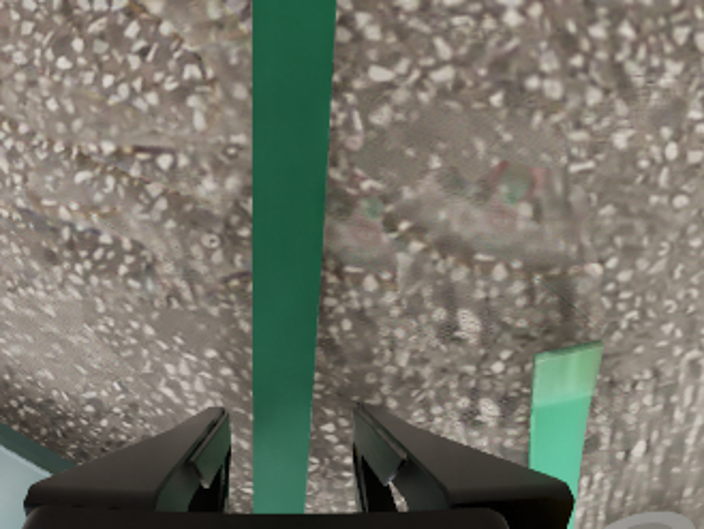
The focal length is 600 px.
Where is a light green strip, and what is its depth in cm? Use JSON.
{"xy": [570, 399], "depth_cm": 12.7}
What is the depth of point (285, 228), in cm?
12.9
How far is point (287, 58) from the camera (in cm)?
10.6
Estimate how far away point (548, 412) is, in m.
0.132
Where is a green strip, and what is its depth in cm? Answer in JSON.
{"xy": [304, 13], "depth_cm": 10.0}
